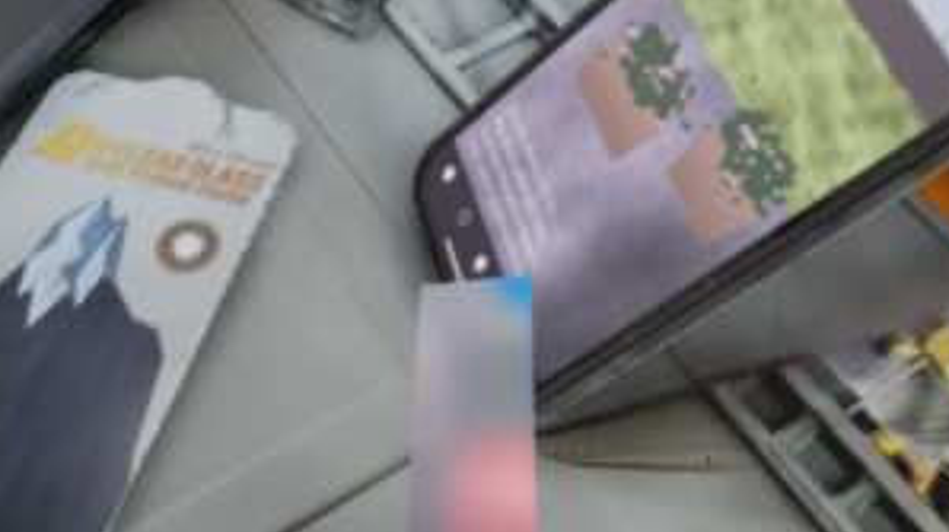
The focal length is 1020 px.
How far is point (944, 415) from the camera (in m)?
0.24
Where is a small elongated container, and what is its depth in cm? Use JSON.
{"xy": [482, 514], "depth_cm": 15.0}
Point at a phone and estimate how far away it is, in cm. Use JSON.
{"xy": [689, 74], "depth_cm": 21.6}
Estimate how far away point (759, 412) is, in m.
0.24
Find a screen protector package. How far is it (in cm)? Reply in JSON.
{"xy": [160, 221], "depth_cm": 26.7}
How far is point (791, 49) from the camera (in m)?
0.20
